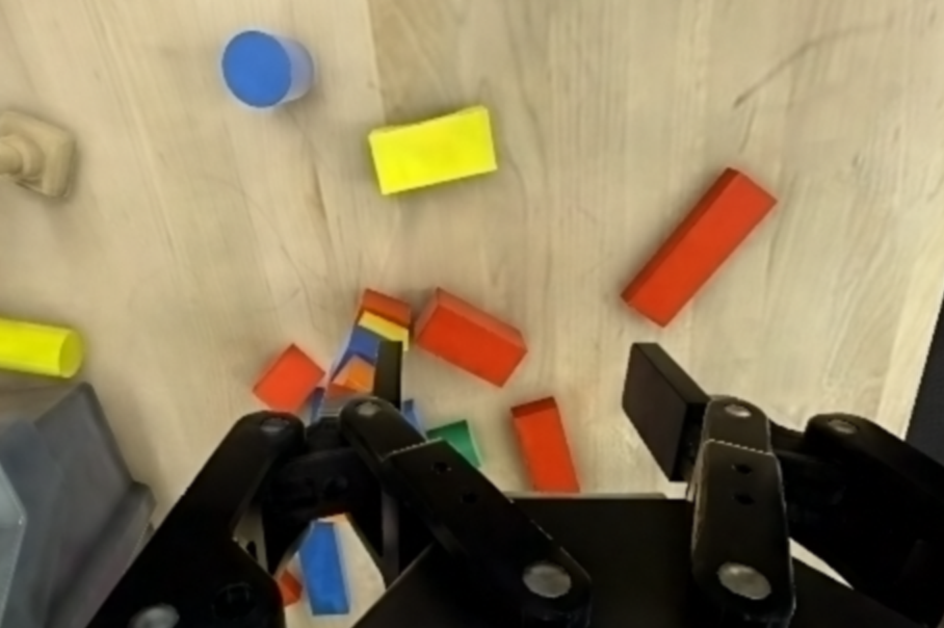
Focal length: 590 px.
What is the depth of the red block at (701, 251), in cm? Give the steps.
Physical size ≈ 3.3 cm
Edge pixels: (675, 229), (720, 267)
Size in the image = √((720 − 675)² + (267 − 229)²) = 59 px
Distance from the camera = focal length × physical size ÷ size in the image = 590 × 3.3 ÷ 59 = 33.0 cm
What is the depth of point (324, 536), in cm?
42.4
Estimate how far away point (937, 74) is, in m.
0.304
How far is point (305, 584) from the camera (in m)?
0.465
